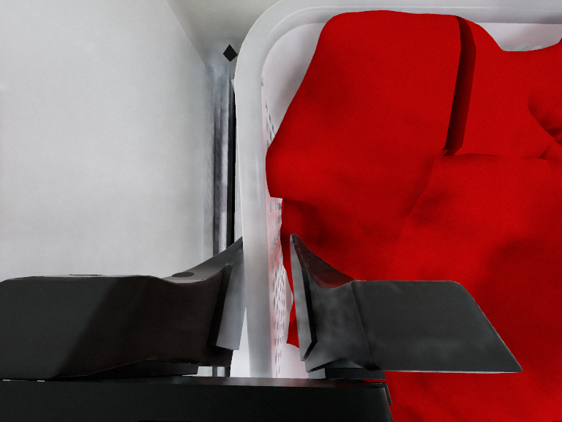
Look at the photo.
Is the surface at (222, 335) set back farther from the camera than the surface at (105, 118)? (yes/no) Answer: No
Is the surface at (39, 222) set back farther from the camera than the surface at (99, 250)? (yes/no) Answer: No
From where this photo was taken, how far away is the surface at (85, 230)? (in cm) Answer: 10.1
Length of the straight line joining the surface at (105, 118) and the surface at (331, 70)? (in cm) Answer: 12.6
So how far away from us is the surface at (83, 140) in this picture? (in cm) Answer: 9.8
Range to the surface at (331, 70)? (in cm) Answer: 9.2
